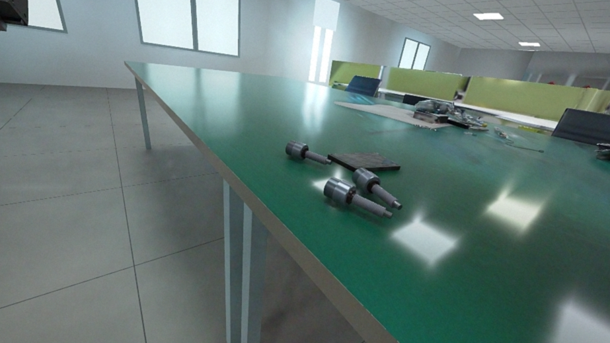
Question: What distance is the grey coil spring at [379, 193] from the camera at? Answer in a sentence.
Answer: Looking through the camera, the grey coil spring at [379, 193] is about 33.2 centimeters away.

Question: If you measured from the camera, would the dark grey rectangular slab at [382, 164] or the grey metal cylinder at [358, 179] be closer? Answer in a sentence.
Answer: The dark grey rectangular slab at [382, 164] and the grey metal cylinder at [358, 179] differ in depth, and the closer of them is the grey metal cylinder.

Question: Tell me how far into the scene point [134, 340] sits, measured from the camera. Answer in a sentence.
Answer: Relative to the camera, point [134, 340] sits at a depth of 81.2 centimeters.

Question: Of point [113, 221] and point [519, 264], which has the smaller depth? Answer in a sentence.
Answer: Between point [519, 264] and point [113, 221], the nearer to the camera turns out to be point [519, 264].

Question: Judging from the image, how far is the grey coil spring at [379, 193] from the grey metal cylinder at [358, 179]? Answer in a sentence.
Answer: The actual distance between the grey coil spring at [379, 193] and the grey metal cylinder at [358, 179] is close to 4.1 centimeters.

Question: What's the distance to point [363, 104] from the camera position? Answer in a sentence.
Answer: The distance between the lens and point [363, 104] is 140.9 centimeters.

Question: What is the true 3D distance from point [519, 264] to the dark grey rectangular slab at [382, 164]? Answer in a sentence.
Answer: Taking depth into account, point [519, 264] and the dark grey rectangular slab at [382, 164] are 25.3 centimeters apart.

